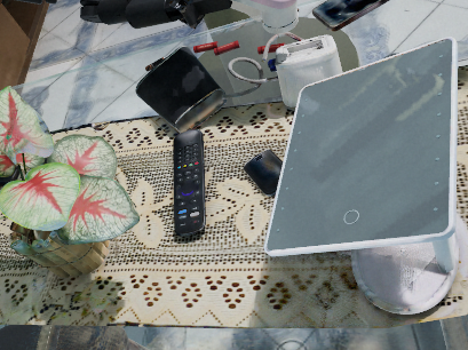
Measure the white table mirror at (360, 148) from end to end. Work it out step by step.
Real size ≈ 25.5 cm
Edge pixels: (360, 66), (361, 291)
Apparent size = √((361 - 360)² + (291 - 66)²) = 225 px
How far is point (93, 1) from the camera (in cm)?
94.4
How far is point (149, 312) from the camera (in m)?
0.676
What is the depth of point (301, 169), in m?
0.501
